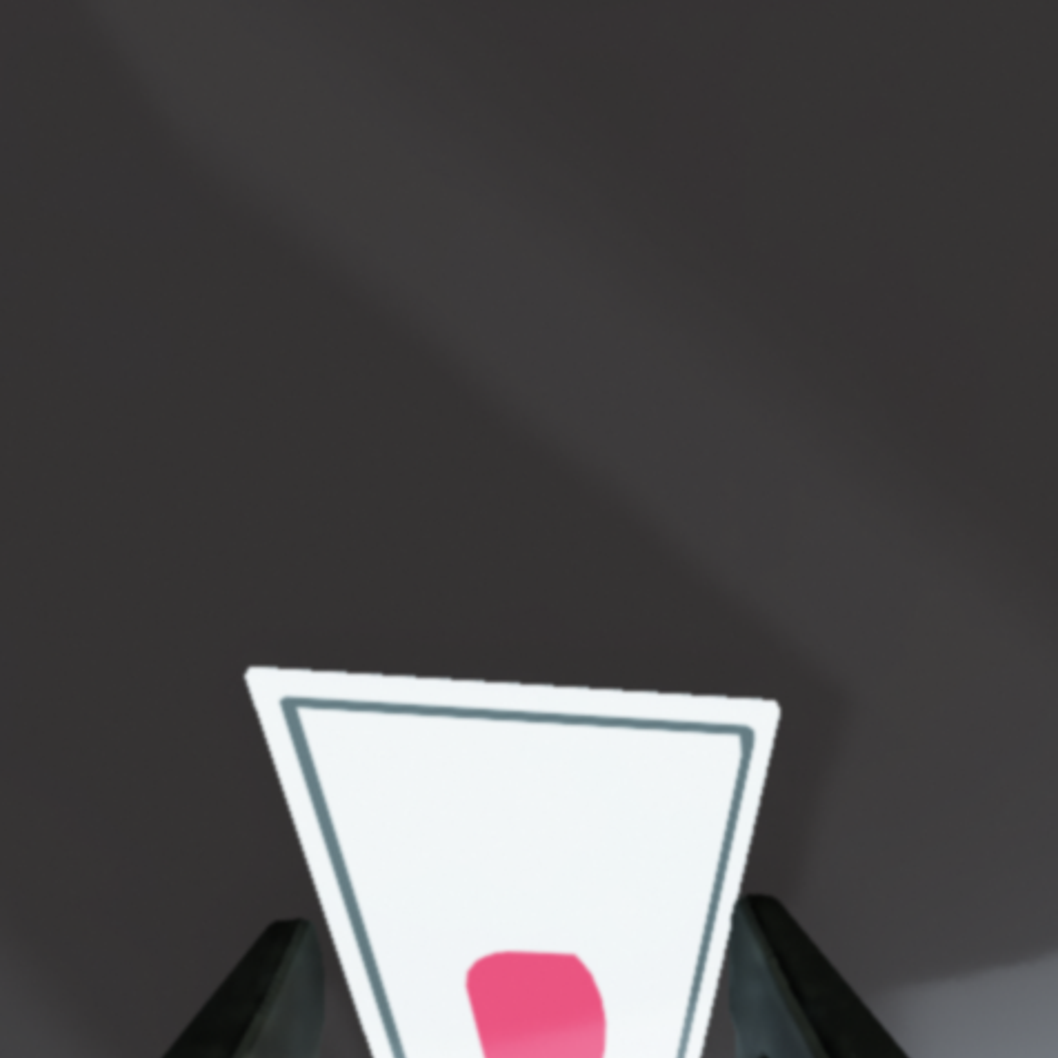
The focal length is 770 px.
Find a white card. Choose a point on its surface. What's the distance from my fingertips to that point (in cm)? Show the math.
Where the fingertips would meet: pixel (524, 938), depth: about 9.3 cm
White card: pixel (565, 939), depth: about 9.2 cm
Ahead = object depth - fingertip depth = 9.2 - 9.3 = -0.1 cm
Right of the fingertips: about 0.5 cm
Down from the fingertips: about -0.1 cm
Distance = sqrt(ahead^2 + right^2 + down^2) = sqrt((-0.1)^2 + 0.5^2 + (-0.1)^2) = 0.5 cm
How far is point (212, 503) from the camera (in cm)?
7.5
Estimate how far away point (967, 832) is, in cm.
9.1
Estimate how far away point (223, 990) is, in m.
0.08
